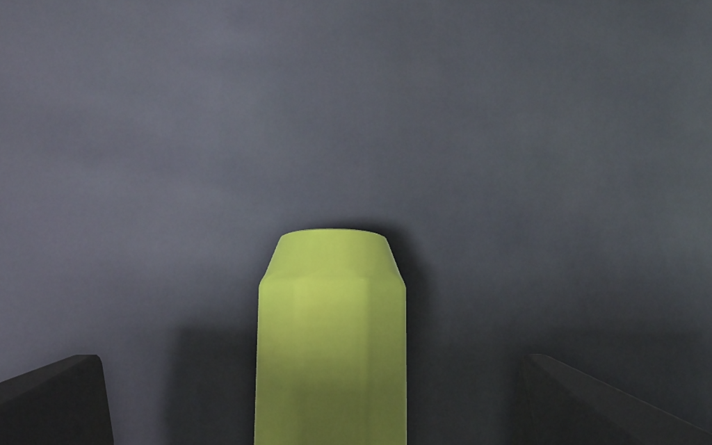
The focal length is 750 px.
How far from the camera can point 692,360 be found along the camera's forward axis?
0.11 metres

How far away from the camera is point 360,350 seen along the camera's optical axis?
86 mm

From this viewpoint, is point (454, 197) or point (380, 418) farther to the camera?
point (454, 197)

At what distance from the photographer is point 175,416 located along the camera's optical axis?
0.347 ft

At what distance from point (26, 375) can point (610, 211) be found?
0.256 feet

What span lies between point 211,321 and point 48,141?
0.04 m

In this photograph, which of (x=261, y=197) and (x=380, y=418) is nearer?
(x=380, y=418)

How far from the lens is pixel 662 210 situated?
107mm

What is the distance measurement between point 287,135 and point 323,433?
0.144 ft

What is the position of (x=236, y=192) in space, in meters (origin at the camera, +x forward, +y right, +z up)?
(0.108, -0.017, 0.004)

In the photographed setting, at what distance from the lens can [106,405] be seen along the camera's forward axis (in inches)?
3.46

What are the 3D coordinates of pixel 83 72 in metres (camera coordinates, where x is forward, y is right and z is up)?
(0.110, -0.040, 0.022)

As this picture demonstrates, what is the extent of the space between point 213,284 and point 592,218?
0.06 m

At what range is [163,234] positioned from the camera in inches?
4.24

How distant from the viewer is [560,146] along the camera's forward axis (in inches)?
4.26

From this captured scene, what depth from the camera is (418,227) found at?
10.7 cm
